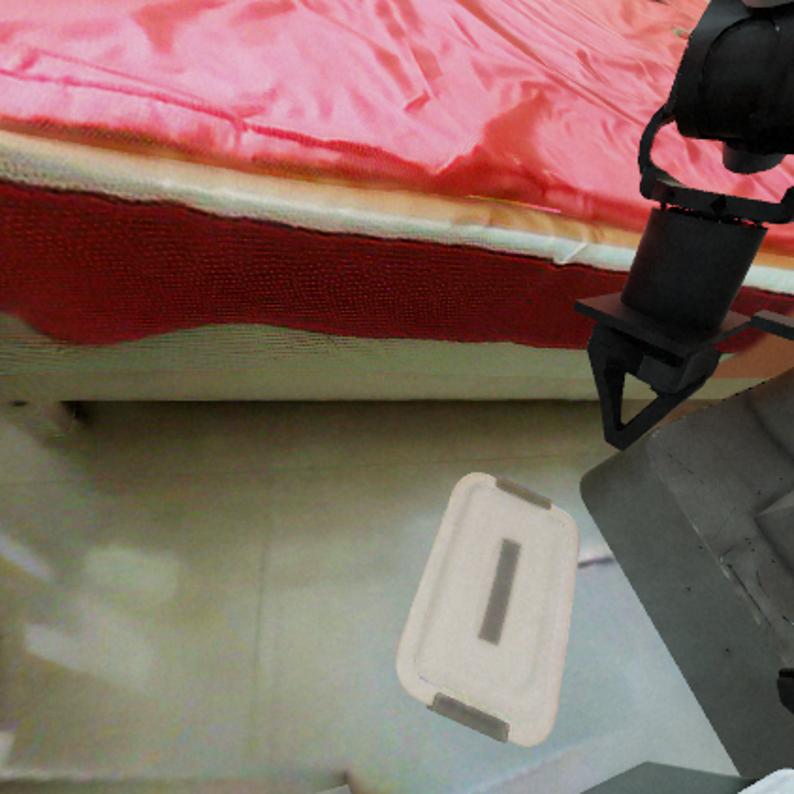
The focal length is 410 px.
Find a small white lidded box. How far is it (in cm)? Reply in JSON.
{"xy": [450, 710], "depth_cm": 44.6}
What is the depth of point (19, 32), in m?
0.312
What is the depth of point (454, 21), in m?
0.633
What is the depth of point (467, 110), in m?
0.469
